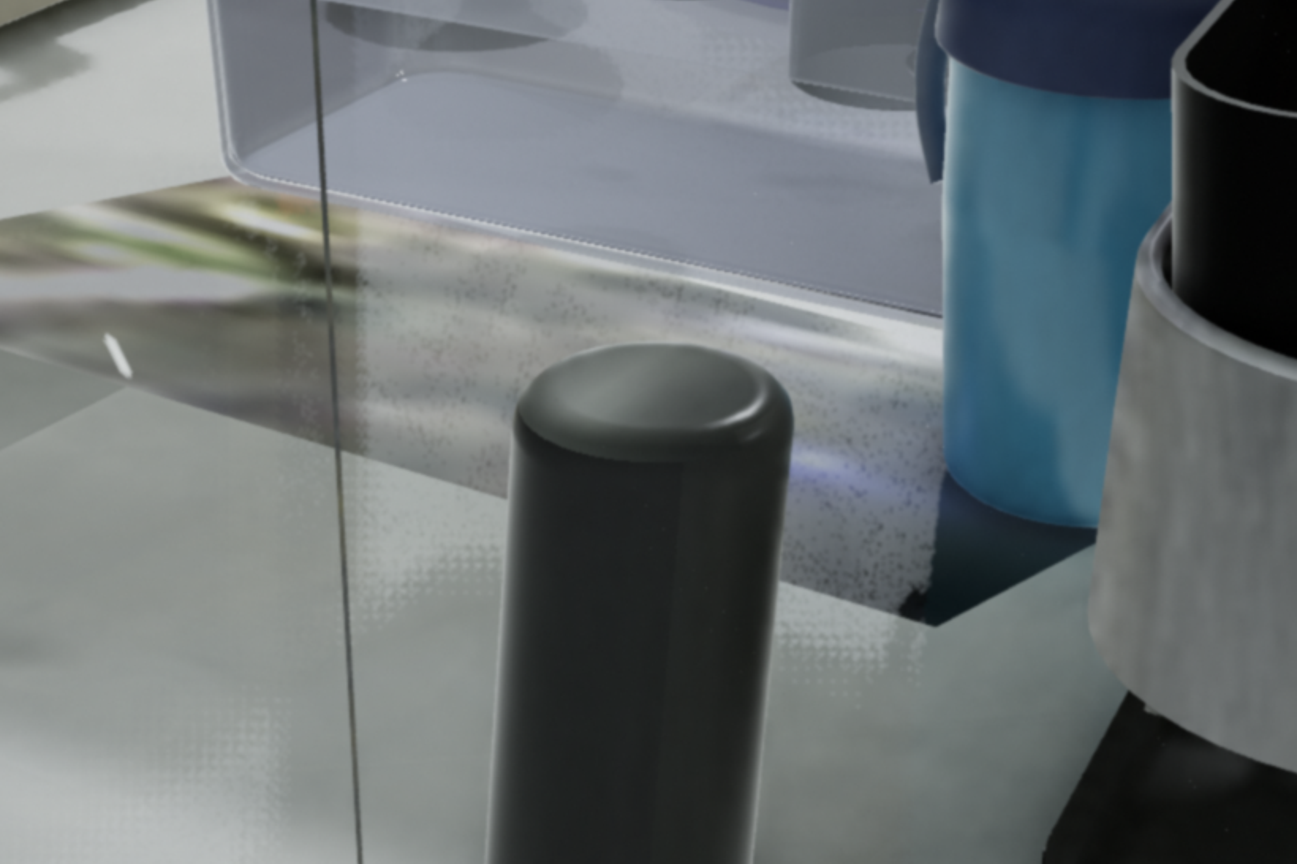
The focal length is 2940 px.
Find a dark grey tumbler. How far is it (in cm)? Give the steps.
Position in the image: (605, 774)
Edge pixels: (496, 665), (768, 689)
Apparent size = √((768 - 496)² + (689 - 665)²) = 273 px
True size ≈ 4.6 cm
Distance = focal length × true size / apparent size = 2940 × 4.6 / 273 = 49.5 cm
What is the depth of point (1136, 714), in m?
0.584
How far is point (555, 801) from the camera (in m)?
0.494
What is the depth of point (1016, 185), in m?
0.643
